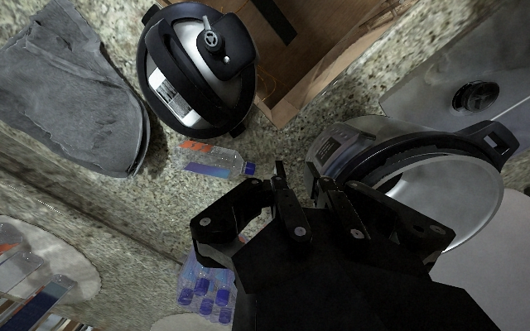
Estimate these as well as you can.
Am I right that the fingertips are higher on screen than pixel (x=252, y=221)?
Yes.

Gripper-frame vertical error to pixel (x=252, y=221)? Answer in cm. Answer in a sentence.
The up/down offset of pixel (x=252, y=221) from the tool axis, in the gripper frame, is 29.7 cm down.

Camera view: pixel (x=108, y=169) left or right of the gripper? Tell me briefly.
My answer: left.

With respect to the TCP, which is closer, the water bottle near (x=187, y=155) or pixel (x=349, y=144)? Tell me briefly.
Looks like pixel (x=349, y=144).

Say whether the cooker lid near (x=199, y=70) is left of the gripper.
Yes

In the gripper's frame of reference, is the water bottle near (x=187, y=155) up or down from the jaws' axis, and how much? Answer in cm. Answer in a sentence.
It's 4.9 cm down in the gripper's frame.

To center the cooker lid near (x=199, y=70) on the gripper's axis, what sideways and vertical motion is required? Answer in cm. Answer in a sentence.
Move 14.3 cm left and 11.0 cm up.

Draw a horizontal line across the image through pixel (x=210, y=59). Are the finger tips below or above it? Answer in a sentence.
In the image, the finger tips are below pixel (x=210, y=59).

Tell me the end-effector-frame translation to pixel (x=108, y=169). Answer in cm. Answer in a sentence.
You'd move 38.4 cm left, 8.5 cm down and 18.0 cm forward.

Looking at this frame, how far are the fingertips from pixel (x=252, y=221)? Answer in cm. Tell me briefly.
approx 38.9 cm

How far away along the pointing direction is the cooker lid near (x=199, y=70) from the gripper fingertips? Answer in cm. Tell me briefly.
Looks like 17.4 cm.

